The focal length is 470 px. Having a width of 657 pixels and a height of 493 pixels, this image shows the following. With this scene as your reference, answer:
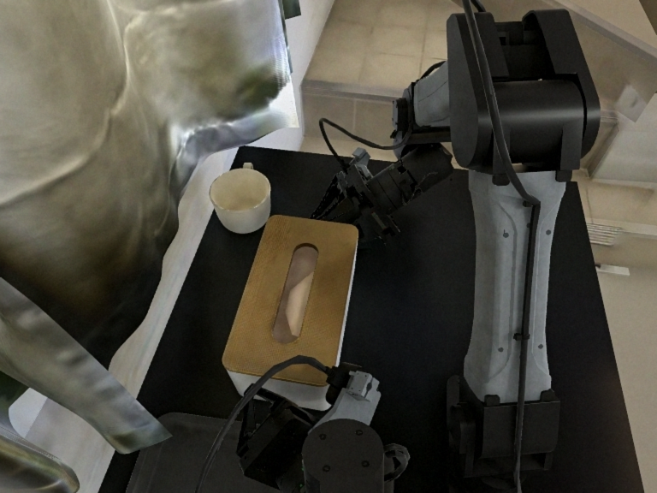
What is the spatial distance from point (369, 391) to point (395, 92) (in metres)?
1.280

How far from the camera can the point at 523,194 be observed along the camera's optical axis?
33.9cm

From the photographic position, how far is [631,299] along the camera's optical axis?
4.879 ft

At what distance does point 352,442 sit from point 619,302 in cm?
145.9

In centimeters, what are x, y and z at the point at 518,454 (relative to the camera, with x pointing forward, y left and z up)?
(40.5, -16.4, -17.9)

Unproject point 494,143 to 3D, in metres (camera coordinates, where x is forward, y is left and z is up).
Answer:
(0.340, -0.119, 0.074)

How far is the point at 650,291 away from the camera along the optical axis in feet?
4.934

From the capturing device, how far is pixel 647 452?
1.217 meters

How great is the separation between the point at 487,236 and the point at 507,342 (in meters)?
0.089

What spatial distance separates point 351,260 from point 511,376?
0.249 metres

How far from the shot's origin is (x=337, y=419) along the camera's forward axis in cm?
35.0

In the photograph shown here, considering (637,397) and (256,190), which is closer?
(256,190)

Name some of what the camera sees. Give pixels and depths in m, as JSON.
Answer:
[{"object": "cream cup", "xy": [248, 198], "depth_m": 0.761}]

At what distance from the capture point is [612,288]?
1512 millimetres

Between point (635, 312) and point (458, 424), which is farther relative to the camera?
point (635, 312)

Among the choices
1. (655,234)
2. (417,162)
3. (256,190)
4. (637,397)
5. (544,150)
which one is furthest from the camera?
(655,234)

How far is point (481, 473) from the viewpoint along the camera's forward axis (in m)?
0.436

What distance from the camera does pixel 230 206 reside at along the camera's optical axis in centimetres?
75.2
